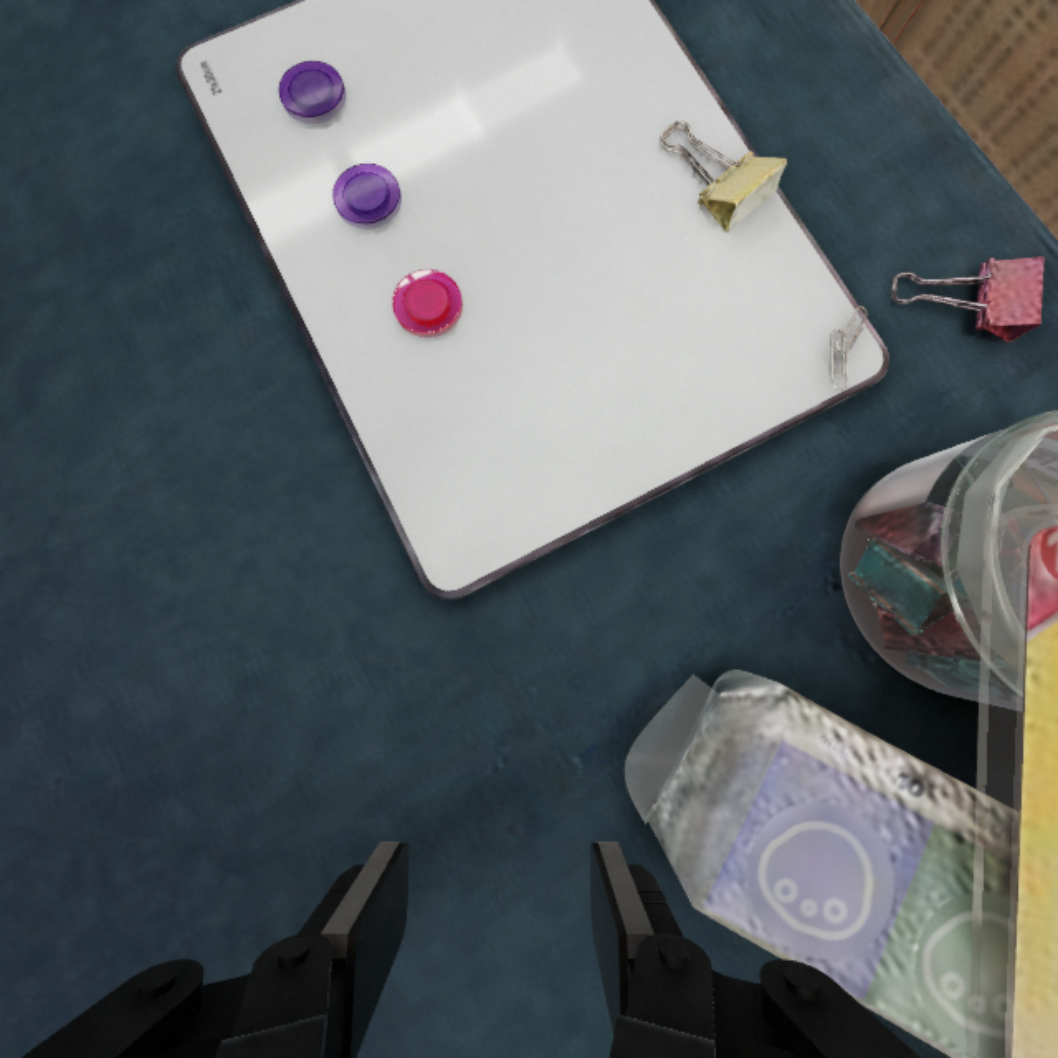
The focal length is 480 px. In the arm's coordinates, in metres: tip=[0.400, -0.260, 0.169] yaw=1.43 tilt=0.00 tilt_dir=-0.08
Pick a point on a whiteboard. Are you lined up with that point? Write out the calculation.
Whiteboard: at (647, 319)
Where the gripper would land: (509, 781)
Error right in the picture ~ 0.062 m
Error up in the picture ~ 0.193 m
Picture right, in the arm's axes = (cos(yaw), sin(yaw)) = (cos(1.43), sin(1.43)) = (0.140, 0.990)
Picture up, in the arm's axes = (-sin(yaw), cos(yaw)) = (-0.990, 0.140)
Move = error right * picture right + error up * picture up = 0.062 * (0.140, 0.990) + 0.193 * (-0.990, 0.140) = (-0.182, 0.088) m
Goal = tip + move = (0.400, -0.260) + (-0.182, 0.088) = (0.218, -0.172) m
Distance to move = sqrt((-0.182)**2 + 0.088**2) = 0.202 m
Lined up (within 0.02 m)? 0.202 >= 0.02, so no
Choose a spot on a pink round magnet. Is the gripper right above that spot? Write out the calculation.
Pink round magnet: at (424, 309)
Where the gripper would land: (509, 781)
Error right in the picture ~ -0.036 m
Error up in the picture ~ 0.194 m
Picture right, in the arm's axes = (cos(yaw), sin(yaw)) = (cos(1.43), sin(1.43)) = (0.140, 0.990)
Picture up, in the arm's axes = (-sin(yaw), cos(yaw)) = (-0.990, 0.140)
Move = error right * picture right + error up * picture up = -0.036 * (0.140, 0.990) + 0.194 * (-0.990, 0.140) = (-0.197, -0.008) m
Goal = tip + move = (0.400, -0.260) + (-0.197, -0.008) = (0.203, -0.268) m
Distance to move = sqrt((-0.197)**2 + (-0.008)**2) = 0.197 m
Lined up (within 0.02 m)? 0.197 >= 0.02, so no
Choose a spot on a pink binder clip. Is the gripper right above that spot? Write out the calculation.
Pink binder clip: at (1022, 278)
Where the gripper would land: (509, 781)
Error right in the picture ~ 0.223 m
Error up in the picture ~ 0.207 m
Picture right, in the arm's axes = (cos(yaw), sin(yaw)) = (cos(1.43), sin(1.43)) = (0.140, 0.990)
Picture up, in the arm's axes = (-sin(yaw), cos(yaw)) = (-0.990, 0.140)
Move = error right * picture right + error up * picture up = 0.223 * (0.140, 0.990) + 0.207 * (-0.990, 0.140) = (-0.174, 0.250) m
Goal = tip + move = (0.400, -0.260) + (-0.174, 0.250) = (0.226, -0.010) m
Distance to move = sqrt((-0.174)**2 + 0.250**2) = 0.305 m
Lined up (within 0.02 m)? 0.305 >= 0.02, so no
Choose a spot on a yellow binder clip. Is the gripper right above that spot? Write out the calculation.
Yellow binder clip: at (734, 187)
Where the gripper would land: (509, 781)
Error right in the picture ~ 0.099 m
Error up in the picture ~ 0.249 m
Picture right, in the arm's axes = (cos(yaw), sin(yaw)) = (cos(1.43), sin(1.43)) = (0.140, 0.990)
Picture up, in the arm's axes = (-sin(yaw), cos(yaw)) = (-0.990, 0.140)
Move = error right * picture right + error up * picture up = 0.099 * (0.140, 0.990) + 0.249 * (-0.990, 0.140) = (-0.233, 0.133) m
Goal = tip + move = (0.400, -0.260) + (-0.233, 0.133) = (0.167, -0.127) m
Distance to move = sqrt((-0.233)**2 + 0.133**2) = 0.268 m
Lined up (within 0.02 m)? 0.268 >= 0.02, so no
